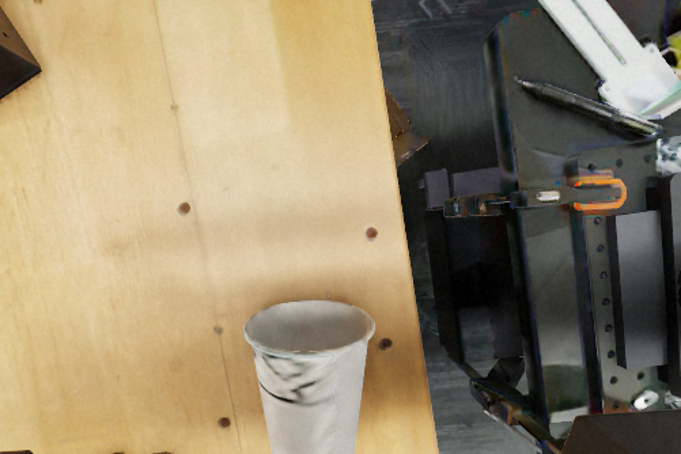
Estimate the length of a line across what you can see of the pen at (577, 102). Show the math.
Actual span ≈ 13.1 cm
Endpoints: (522, 82), (659, 132)
Span in the image = sqrt((659 - 522)^2 + (132 - 82)^2) = 146 px
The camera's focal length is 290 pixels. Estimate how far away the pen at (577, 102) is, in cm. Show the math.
Depth = focal length * actual span / span in the image = 290 * 13.1 / 146 = 26.0 cm
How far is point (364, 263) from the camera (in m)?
0.21
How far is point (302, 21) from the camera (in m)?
0.20
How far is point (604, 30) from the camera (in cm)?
26.4
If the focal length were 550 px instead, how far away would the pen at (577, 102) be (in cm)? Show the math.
Depth = focal length * actual span / span in the image = 550 * 13.1 / 146 = 49.3 cm
